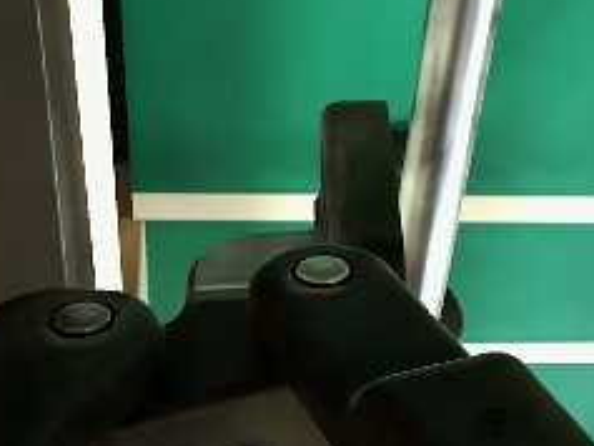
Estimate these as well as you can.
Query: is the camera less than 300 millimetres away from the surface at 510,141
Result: no
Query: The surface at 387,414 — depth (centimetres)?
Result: ~10.0 centimetres
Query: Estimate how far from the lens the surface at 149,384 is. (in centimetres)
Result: ~11.8 centimetres
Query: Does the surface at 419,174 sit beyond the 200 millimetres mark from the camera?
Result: yes
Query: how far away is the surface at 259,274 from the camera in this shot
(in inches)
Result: ~4.9 inches
